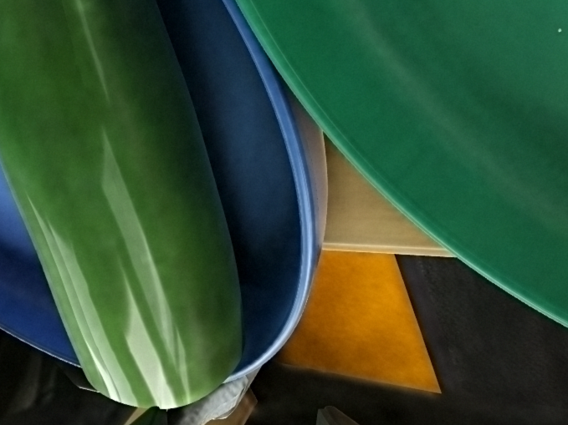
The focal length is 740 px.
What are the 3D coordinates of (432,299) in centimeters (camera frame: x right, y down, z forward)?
(26.0, 15.4, 133.2)

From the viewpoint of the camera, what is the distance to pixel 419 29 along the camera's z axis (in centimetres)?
11.8

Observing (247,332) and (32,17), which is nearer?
(32,17)

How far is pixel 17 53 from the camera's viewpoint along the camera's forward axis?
0.376 feet

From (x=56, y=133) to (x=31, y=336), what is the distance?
0.13 m

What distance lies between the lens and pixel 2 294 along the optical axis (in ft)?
0.78

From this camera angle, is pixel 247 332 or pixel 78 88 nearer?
pixel 78 88

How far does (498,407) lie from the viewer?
4.751ft

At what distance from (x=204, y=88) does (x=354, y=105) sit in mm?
43

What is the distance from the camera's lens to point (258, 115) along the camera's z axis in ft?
0.48

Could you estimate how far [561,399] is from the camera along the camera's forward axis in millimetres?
1350

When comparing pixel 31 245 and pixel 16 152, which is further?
pixel 31 245

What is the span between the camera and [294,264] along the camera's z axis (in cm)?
16.6

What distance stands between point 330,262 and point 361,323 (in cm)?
16.2

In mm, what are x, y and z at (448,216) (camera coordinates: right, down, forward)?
(26, 1, 119)

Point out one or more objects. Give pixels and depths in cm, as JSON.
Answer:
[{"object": "cucumber", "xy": [150, 316], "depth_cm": 14.5}]

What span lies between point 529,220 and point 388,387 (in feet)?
4.96

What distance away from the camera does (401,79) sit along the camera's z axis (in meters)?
0.12
